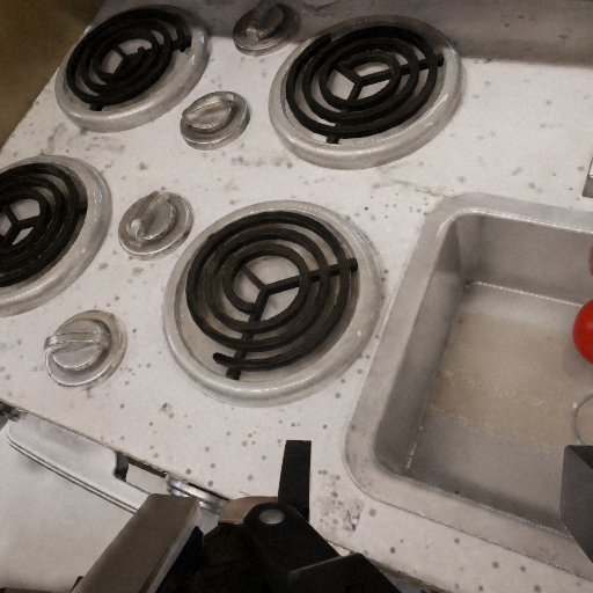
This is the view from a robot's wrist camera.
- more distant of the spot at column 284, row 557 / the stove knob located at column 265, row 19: stove knob located at column 265, row 19
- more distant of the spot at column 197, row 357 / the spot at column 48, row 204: spot at column 48, row 204
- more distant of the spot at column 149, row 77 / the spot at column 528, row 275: spot at column 149, row 77
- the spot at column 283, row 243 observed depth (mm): 370
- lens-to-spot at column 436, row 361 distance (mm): 382
